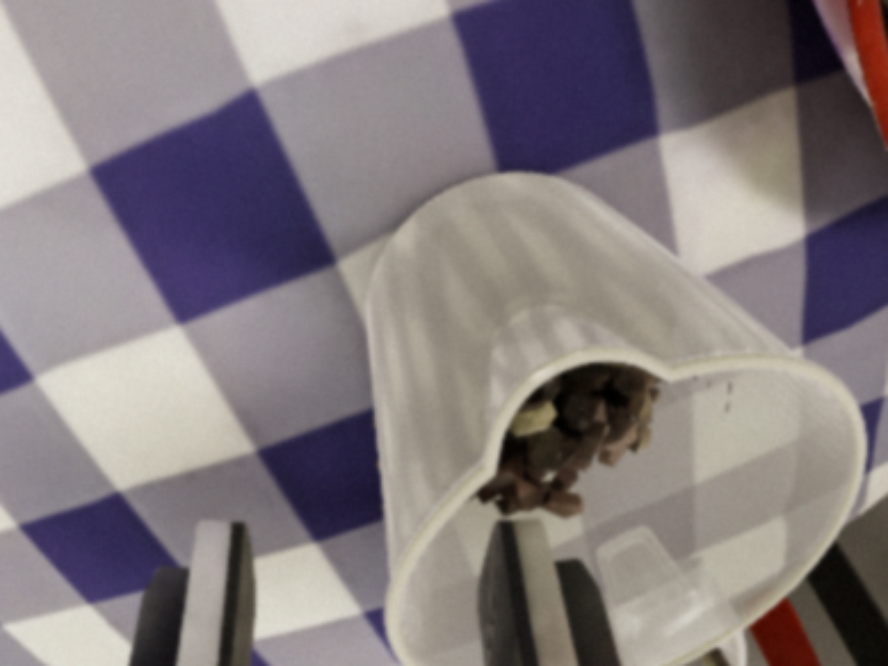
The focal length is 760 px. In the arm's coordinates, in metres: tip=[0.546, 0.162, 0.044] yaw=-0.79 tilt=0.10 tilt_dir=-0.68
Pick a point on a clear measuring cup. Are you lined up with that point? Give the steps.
Clear measuring cup: at (464, 272)
Where the gripper would land: (321, 278)
Gap right in the image: about 0.021 m
Gap up in the image: about 0.024 m
Image right, in the arm's axes = (cos(yaw), sin(yaw)) = (cos(-0.79), sin(-0.79)) = (0.704, -0.710)
Image up, in the arm's axes = (-sin(yaw), cos(yaw)) = (0.710, 0.704)
Move = gap right * image right + gap up * image up = 0.021 * (0.704, -0.710) + 0.024 * (0.710, 0.704) = (0.032, 0.002) m
New position = tip + move = (0.546, 0.162) + (0.032, 0.002) = (0.578, 0.164) m
Distance to move = sqrt(0.032^2 + 0.002^2) = 0.032 m
Lined up (within 0.02 m)? 0.032 >= 0.02, so no
